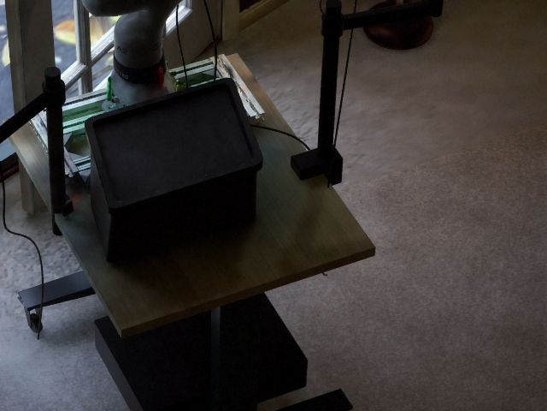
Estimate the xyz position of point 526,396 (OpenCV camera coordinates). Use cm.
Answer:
(63.9, 48.1, 519.6)

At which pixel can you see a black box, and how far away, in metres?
(208,145), 4.509 metres

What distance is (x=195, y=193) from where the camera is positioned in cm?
445.1

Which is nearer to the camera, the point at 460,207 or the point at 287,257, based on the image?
the point at 287,257

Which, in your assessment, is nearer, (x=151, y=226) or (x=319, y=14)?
(x=151, y=226)

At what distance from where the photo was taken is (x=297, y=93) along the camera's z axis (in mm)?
5990

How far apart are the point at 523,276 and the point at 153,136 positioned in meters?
1.387

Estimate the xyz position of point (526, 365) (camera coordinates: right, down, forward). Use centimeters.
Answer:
(64.8, 40.9, 526.9)

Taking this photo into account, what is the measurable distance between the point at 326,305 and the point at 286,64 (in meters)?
0.966

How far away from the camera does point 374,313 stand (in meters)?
5.383

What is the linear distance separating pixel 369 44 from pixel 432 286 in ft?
3.257

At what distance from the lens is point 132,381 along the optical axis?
485.0 cm

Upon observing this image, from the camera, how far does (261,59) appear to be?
609.4 centimetres

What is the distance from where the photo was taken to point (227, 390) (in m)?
4.737

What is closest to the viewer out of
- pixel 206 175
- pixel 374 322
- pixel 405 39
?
pixel 206 175

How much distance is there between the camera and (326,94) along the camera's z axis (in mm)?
4597

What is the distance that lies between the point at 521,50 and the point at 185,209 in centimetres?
197.8

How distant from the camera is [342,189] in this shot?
18.734 feet
